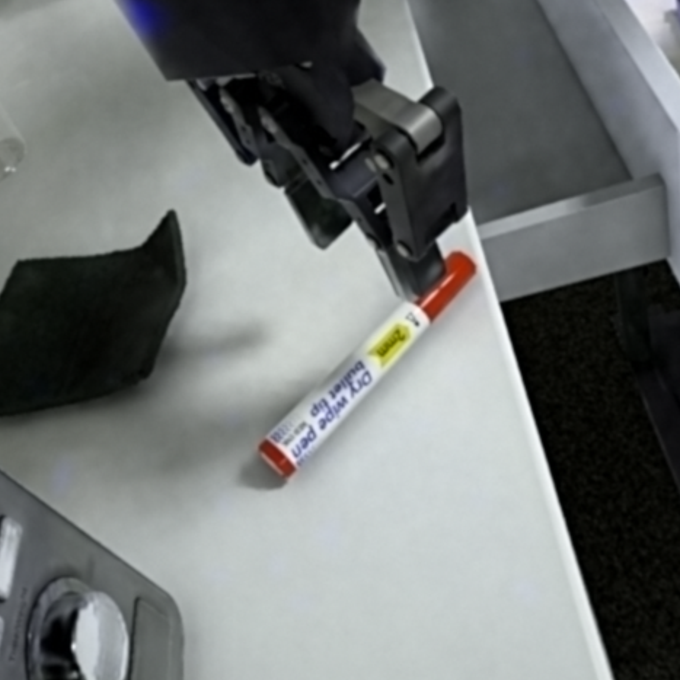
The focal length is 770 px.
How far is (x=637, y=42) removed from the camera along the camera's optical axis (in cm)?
53.6

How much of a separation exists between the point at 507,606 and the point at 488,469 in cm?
5.4

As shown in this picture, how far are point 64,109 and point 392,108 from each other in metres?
0.52

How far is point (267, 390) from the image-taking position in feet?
1.27

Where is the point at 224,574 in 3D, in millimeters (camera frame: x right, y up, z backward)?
(-51, -100, -336)

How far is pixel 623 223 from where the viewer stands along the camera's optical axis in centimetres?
57.0

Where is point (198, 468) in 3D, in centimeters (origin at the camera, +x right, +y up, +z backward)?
(-7.0, -6.2, -37.3)

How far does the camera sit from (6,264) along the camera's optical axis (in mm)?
534

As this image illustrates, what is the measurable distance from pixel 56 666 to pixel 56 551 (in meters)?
0.04

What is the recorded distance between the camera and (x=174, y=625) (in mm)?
301

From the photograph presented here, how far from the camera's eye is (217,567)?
1.112 feet

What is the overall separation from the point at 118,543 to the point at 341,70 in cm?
24.7

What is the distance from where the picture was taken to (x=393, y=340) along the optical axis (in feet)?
1.18

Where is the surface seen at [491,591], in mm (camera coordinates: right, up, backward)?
(53, -91, -300)

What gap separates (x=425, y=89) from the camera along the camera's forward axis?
1.600 feet

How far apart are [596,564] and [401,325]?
3.109 feet

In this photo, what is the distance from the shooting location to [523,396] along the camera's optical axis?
34.4cm
